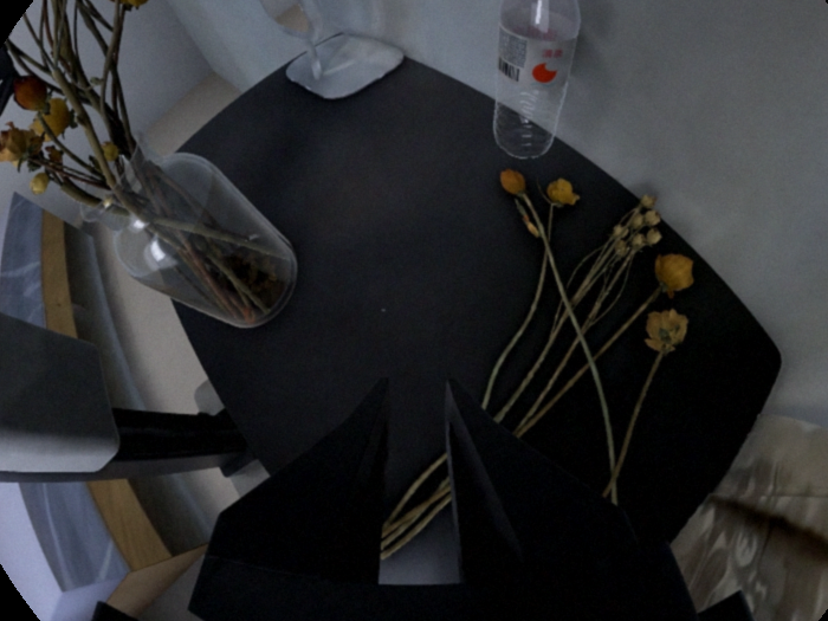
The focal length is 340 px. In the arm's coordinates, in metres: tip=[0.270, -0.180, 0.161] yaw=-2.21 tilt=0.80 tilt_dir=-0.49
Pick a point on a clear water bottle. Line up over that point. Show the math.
Clear water bottle: at (549, 17)
Spot straight below the gripper: (445, 400)
Error right in the picture ≈ 0.087 m
Error up in the picture ≈ 0.233 m
Picture right, in the arm's axes = (cos(yaw), sin(yaw)) = (cos(-2.21), sin(-2.21)) = (-0.597, -0.803)
Picture up, in the arm's axes = (-sin(yaw), cos(yaw)) = (0.803, -0.597)
Move = error right × picture right + error up × picture up = 0.087 × (-0.597, -0.803) + 0.233 × (0.803, -0.597) = (0.135, -0.209) m
Target = tip + move = (0.270, -0.180) + (0.135, -0.209) = (0.405, -0.389) m
Length of the move = √(0.135² + (-0.209)²) = 0.249 m
Lined up before the move (within 0.02 m)? 0.249 ≥ 0.02, so no
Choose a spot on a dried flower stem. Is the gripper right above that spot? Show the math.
Dried flower stem: at (109, 176)
Spot straight below the gripper: (445, 400)
Error right in the picture ≈ -0.167 m
Error up in the picture ≈ 0.097 m
Picture right, in the arm's axes = (cos(yaw), sin(yaw)) = (cos(-2.21), sin(-2.21)) = (-0.597, -0.803)
Picture up, in the arm's axes = (-sin(yaw), cos(yaw)) = (0.803, -0.597)
Move = error right × picture right + error up × picture up = -0.167 × (-0.597, -0.803) + 0.097 × (0.803, -0.597) = (0.178, 0.076) m
Target = tip + move = (0.270, -0.180) + (0.178, 0.076) = (0.448, -0.104) m
Length of the move = √(0.178² + 0.076²) = 0.194 m
Lined up (within 0.02 m)? 0.194 ≥ 0.02, so no
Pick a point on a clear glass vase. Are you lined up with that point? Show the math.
Clear glass vase: at (150, 222)
Spot straight below the gripper: (445, 400)
Error right in the picture ≈ -0.166 m
Error up in the picture ≈ 0.088 m
Picture right, in the arm's axes = (cos(yaw), sin(yaw)) = (cos(-2.21), sin(-2.21)) = (-0.597, -0.803)
Picture up, in the arm's axes = (-sin(yaw), cos(yaw)) = (0.803, -0.597)
Move = error right × picture right + error up × picture up = -0.166 × (-0.597, -0.803) + 0.088 × (0.803, -0.597) = (0.170, 0.081) m
Target = tip + move = (0.270, -0.180) + (0.170, 0.081) = (0.440, -0.099) m
Length of the move = √(0.170² + 0.081²) = 0.188 m
Lined up (within 0.02 m)? 0.188 ≥ 0.02, so no
